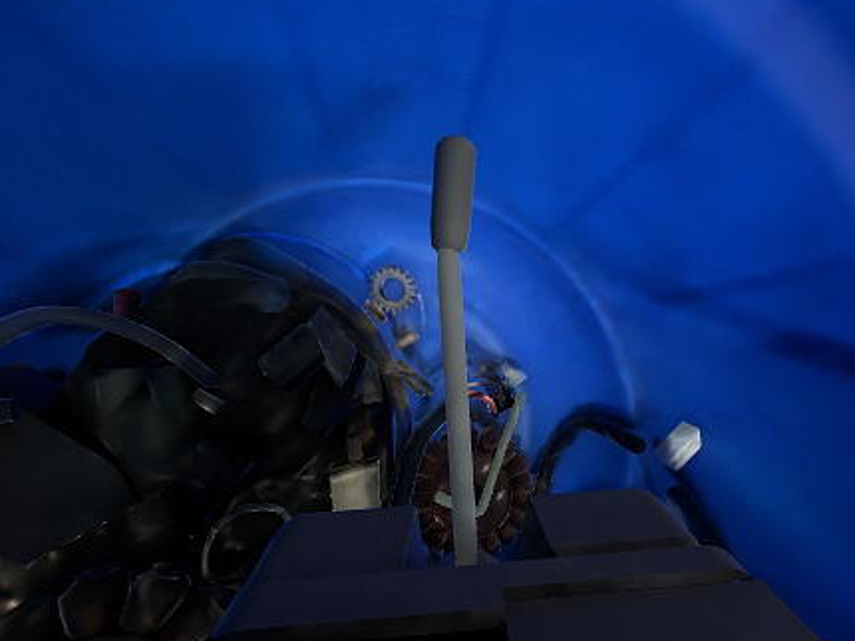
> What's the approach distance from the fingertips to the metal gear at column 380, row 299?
About 19.5 centimeters along the axis.
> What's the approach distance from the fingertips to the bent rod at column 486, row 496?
About 10.7 centimeters along the axis.
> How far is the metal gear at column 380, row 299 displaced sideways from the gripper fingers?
Should be 6.4 centimeters to the left.
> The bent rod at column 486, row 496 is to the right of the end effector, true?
yep
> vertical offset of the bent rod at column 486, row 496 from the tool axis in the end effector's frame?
Shift 6.1 centimeters down.
